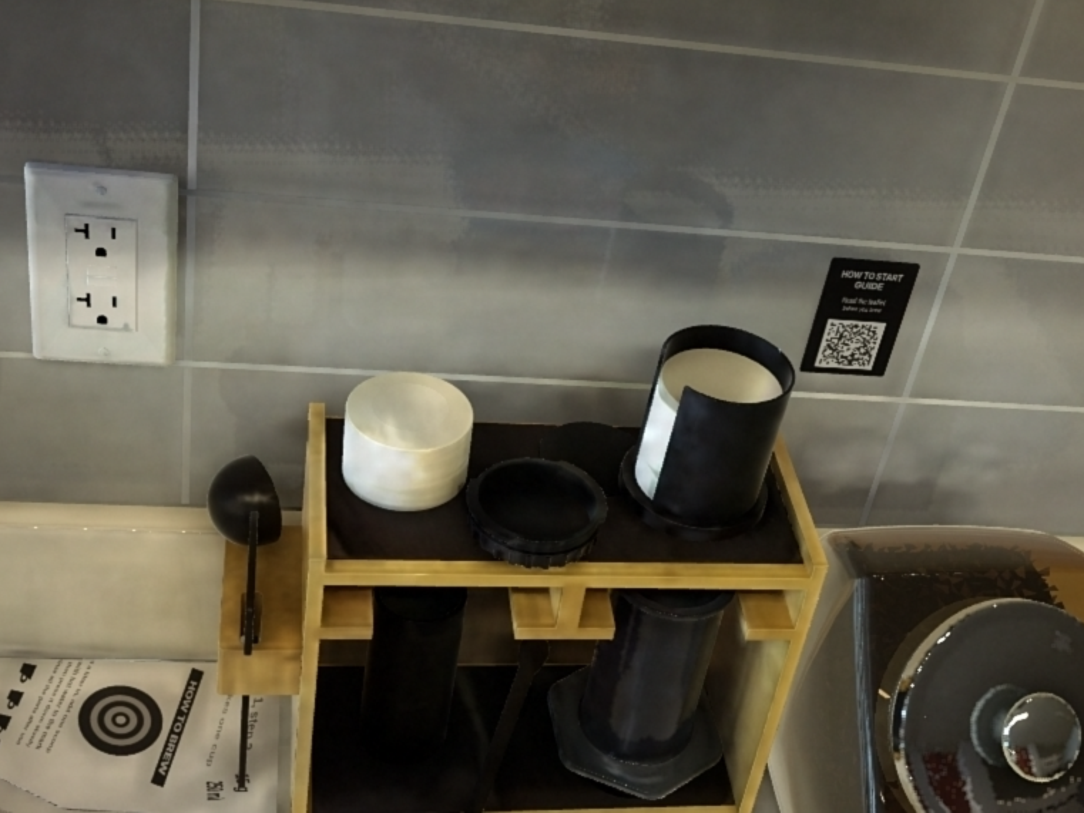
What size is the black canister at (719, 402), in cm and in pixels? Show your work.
Actual size ≈ 11.0 cm
Endpoints: (675, 536), (744, 330)
Size in the image = √((744 − 675)² + (536 − 330)²) = 217 px
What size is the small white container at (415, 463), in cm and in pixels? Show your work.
Actual size ≈ 7.1 cm
Endpoints: (404, 510), (411, 371)
Size in the image = √((411 − 404)² + (510 − 371)²) = 139 px
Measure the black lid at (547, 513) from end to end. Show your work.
Actual size ≈ 6.8 cm
Endpoints: (467, 513), (606, 513)
Size in the image = 606 − 467 = 139 px
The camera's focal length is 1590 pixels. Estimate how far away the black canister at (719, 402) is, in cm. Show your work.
Depth = focal length × actual size ÷ size in the image = 1590 × 11.0 ÷ 217 = 80.6 cm
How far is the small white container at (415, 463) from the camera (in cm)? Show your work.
Depth = focal length × actual size ÷ size in the image = 1590 × 7.1 ÷ 139 = 81.2 cm
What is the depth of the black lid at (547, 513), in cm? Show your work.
Depth = focal length × actual size ÷ size in the image = 1590 × 6.8 ÷ 139 = 77.8 cm
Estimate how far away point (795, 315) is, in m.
0.870
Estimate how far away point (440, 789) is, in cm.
87.4
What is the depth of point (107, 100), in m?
0.738
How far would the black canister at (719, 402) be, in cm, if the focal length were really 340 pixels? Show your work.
Depth = focal length × actual size ÷ size in the image = 340 × 11.0 ÷ 217 = 17.2 cm
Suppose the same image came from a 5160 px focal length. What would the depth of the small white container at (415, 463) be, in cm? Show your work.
Depth = focal length × actual size ÷ size in the image = 5160 × 7.1 ÷ 139 = 263.6 cm
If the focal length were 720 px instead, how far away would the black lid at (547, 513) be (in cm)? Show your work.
Depth = focal length × actual size ÷ size in the image = 720 × 6.8 ÷ 139 = 35.2 cm
